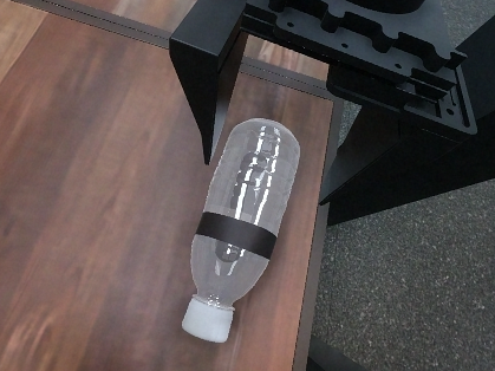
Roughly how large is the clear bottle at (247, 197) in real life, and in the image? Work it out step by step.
Real size: about 13.8 cm
Edge pixels: (214, 307), (271, 120)
Size in the image = sqrt((271 - 214)^2 + (307 - 120)^2) = 195 px
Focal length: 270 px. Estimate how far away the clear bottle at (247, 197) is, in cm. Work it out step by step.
Distance = focal length * real size / size in the image = 270 * 13.8 / 195 = 19.1 cm
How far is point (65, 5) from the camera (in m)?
0.279
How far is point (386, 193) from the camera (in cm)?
58.6
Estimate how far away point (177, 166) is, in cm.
24.7
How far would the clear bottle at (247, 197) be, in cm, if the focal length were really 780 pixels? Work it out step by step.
Distance = focal length * real size / size in the image = 780 * 13.8 / 195 = 55.2 cm
